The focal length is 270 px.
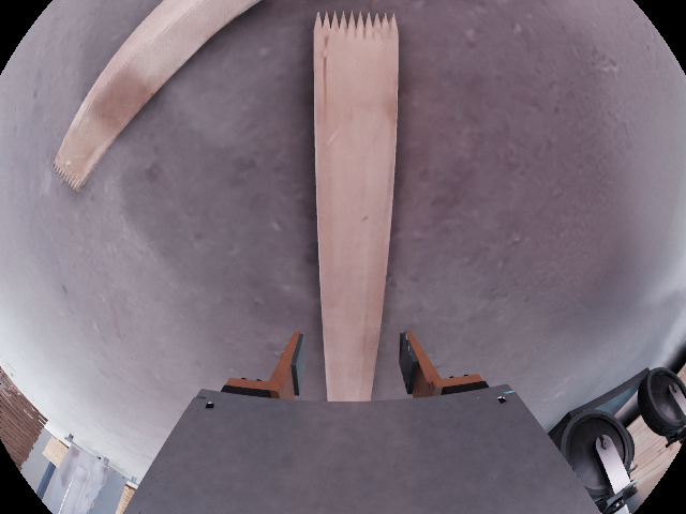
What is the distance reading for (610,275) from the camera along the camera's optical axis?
172mm

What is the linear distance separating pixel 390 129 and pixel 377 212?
0.143ft

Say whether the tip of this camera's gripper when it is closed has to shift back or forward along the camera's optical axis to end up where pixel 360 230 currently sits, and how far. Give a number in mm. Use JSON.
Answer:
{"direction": "back", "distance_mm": 34}

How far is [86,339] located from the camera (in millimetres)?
236

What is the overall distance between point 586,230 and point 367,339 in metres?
0.20

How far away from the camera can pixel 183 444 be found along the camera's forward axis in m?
0.07

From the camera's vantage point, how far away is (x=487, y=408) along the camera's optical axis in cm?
8.7

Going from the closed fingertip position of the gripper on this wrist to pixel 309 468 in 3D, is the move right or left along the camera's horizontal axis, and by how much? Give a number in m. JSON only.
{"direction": "left", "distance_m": 0.017}

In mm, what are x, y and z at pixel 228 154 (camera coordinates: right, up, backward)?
(-67, 60, -139)

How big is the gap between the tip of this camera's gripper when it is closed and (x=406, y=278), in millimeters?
61

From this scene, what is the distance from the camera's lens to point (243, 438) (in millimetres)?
76

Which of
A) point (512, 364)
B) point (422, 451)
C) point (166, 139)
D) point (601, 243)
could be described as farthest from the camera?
point (512, 364)

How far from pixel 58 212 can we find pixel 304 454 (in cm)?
29.3

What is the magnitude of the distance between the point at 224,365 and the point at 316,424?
0.18 m

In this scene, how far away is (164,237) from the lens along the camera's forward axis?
0.16 m

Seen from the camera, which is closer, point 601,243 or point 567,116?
point 567,116

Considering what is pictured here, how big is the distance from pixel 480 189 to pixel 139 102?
0.22 meters

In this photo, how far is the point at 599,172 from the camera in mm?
129

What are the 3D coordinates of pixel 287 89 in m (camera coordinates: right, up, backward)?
(-0.030, 0.090, -0.122)

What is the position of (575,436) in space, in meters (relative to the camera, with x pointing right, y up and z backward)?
(0.408, -0.316, -0.265)

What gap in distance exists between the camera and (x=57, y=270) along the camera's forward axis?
182mm

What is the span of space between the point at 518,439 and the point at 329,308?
0.424 feet

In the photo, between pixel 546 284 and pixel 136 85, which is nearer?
pixel 136 85

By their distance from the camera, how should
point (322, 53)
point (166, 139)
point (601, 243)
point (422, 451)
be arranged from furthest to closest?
point (601, 243)
point (166, 139)
point (322, 53)
point (422, 451)

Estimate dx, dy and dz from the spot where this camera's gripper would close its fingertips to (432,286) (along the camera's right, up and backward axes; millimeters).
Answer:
(56, 43, -3)

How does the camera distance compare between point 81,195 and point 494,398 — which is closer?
point 494,398

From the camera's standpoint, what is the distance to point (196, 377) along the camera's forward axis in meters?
0.24
